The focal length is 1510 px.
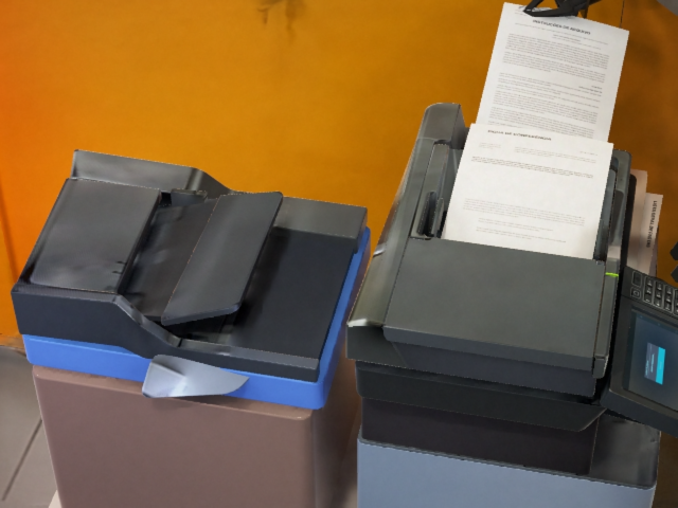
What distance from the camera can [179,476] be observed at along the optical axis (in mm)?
2257

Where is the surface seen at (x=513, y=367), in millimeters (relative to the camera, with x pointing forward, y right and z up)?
(1924, 223, -145)

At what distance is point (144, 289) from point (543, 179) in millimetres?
588

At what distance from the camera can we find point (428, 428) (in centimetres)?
210.6

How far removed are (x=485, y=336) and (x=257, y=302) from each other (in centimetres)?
41.1

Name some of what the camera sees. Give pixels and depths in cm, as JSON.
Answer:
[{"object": "dark grey office machine", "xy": [470, 295], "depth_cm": 195.8}]

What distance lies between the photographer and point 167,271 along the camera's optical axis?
84.65 inches

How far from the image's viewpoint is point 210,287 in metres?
2.093

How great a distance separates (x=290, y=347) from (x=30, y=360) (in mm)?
388

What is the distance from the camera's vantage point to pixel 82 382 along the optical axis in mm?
2164

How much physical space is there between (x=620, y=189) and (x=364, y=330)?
0.494 meters

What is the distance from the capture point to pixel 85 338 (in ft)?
7.020

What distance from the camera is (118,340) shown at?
2.129 meters

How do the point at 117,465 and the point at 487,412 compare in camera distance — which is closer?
the point at 487,412

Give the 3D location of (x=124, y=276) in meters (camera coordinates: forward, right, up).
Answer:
(2.129, -0.303, -0.032)

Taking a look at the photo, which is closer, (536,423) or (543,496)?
(536,423)

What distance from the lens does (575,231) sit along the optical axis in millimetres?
2089

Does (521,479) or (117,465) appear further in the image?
(117,465)
